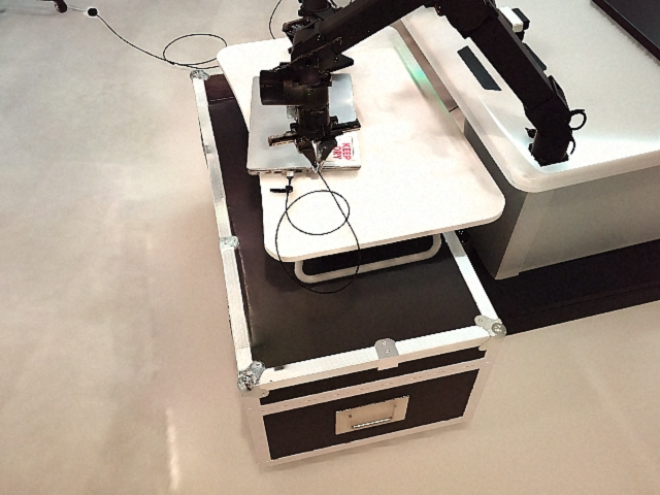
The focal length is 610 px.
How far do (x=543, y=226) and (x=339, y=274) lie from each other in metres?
0.630

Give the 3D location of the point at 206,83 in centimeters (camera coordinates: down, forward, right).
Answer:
(-47.2, 175.1, -35.4)

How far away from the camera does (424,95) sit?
4.589 ft

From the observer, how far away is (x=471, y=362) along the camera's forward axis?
1.256 metres

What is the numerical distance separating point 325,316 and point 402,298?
0.537ft

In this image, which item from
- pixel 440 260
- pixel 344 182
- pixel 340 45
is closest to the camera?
pixel 340 45

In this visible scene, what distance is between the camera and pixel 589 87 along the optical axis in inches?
50.08

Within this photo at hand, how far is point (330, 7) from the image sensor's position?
139.4 cm

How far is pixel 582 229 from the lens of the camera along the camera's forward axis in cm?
164.3

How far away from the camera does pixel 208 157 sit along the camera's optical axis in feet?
5.046

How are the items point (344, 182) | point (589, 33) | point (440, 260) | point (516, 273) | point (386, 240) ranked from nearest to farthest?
point (386, 240) < point (344, 182) < point (440, 260) < point (589, 33) < point (516, 273)

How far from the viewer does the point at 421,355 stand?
118.4 cm

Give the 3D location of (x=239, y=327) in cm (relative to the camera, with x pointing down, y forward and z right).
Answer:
(15.8, 120.5, -17.8)

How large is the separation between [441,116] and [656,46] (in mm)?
475

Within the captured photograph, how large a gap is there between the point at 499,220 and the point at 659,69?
487 millimetres

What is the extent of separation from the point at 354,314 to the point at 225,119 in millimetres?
714

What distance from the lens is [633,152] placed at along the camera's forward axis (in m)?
1.137

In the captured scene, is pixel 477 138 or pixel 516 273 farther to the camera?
pixel 516 273

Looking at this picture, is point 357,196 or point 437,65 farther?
point 437,65

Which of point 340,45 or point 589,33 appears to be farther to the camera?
point 589,33

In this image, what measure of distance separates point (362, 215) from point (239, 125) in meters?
0.619

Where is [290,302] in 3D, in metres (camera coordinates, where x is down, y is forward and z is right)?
(0.112, 1.246, -0.081)

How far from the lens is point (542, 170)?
111.6cm
